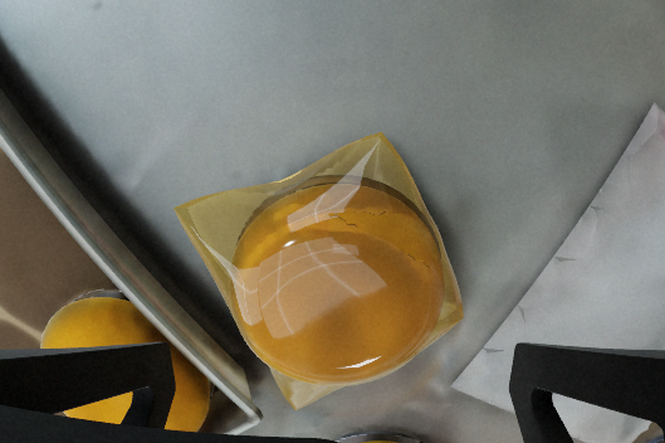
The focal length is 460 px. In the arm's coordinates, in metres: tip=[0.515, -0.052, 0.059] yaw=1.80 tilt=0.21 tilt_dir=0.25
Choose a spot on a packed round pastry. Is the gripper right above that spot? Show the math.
Packed round pastry: at (346, 305)
Going straight down, the gripper lands at: (341, 287)
Error right in the picture: about 0.002 m
Error up in the picture: about -0.007 m
Picture right, in the arm's axes = (cos(yaw), sin(yaw)) = (cos(1.80), sin(1.80)) = (-0.227, 0.974)
Picture up, in the arm's axes = (-sin(yaw), cos(yaw)) = (-0.974, -0.227)
Move = error right * picture right + error up * picture up = 0.002 * (-0.227, 0.974) + (-0.007) * (-0.974, -0.227) = (0.006, 0.004) m
New position = tip + move = (0.515, -0.052) + (0.006, 0.004) = (0.521, -0.048) m
Distance to move = sqrt(0.006^2 + 0.004^2) = 0.007 m
Lined up (within 0.02 m)? 0.007 < 0.02, so yes
